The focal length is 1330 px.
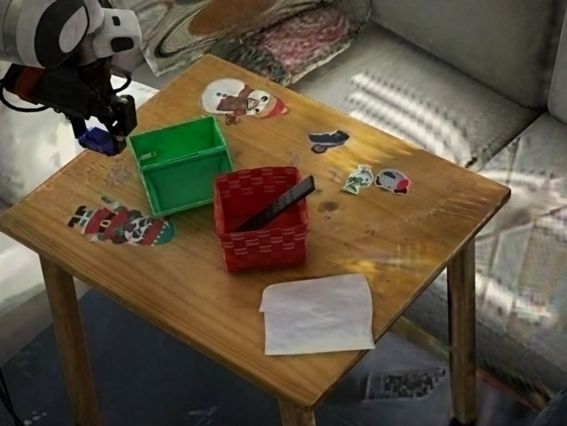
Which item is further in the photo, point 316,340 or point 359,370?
point 359,370

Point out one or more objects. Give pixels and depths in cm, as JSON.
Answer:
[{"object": "white paper sheet", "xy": [307, 313], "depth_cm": 183.3}, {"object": "remote control", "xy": [251, 224], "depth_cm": 191.4}, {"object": "toy car", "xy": [103, 144], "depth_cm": 192.9}, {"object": "green box", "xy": [183, 172], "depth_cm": 201.3}]

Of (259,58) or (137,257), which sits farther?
(259,58)

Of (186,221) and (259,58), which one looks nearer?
(186,221)

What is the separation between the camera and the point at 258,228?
1.90 m

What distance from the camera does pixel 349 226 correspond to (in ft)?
6.41

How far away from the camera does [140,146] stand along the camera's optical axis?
6.723 ft

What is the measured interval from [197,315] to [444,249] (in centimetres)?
36.8

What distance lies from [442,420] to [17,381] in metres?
0.79

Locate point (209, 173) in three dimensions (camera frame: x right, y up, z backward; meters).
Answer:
(-0.113, 0.060, -2.025)

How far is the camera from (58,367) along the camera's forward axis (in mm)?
2492

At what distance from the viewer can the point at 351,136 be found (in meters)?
2.10

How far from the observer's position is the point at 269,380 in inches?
69.11

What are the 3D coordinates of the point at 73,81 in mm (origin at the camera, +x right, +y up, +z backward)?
(-279, 175, -1766)

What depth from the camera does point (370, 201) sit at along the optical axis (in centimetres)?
198.8

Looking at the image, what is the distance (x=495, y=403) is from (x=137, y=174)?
30.99 inches

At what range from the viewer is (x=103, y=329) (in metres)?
2.55

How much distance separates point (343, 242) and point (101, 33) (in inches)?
18.14
